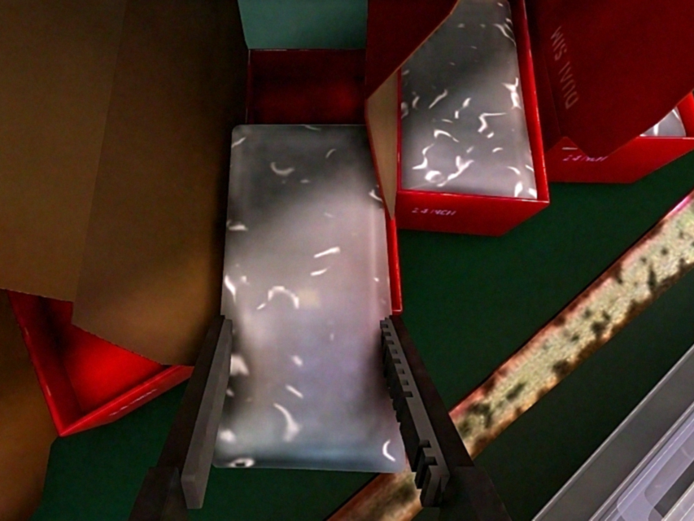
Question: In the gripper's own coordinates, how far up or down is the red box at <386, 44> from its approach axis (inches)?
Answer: up: 3.4 inches

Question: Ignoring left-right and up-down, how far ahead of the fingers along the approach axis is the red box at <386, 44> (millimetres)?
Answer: 13 millimetres

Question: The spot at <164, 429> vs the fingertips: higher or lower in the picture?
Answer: lower

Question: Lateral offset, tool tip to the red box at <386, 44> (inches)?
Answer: right: 0.8 inches

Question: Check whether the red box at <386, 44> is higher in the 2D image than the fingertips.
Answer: yes

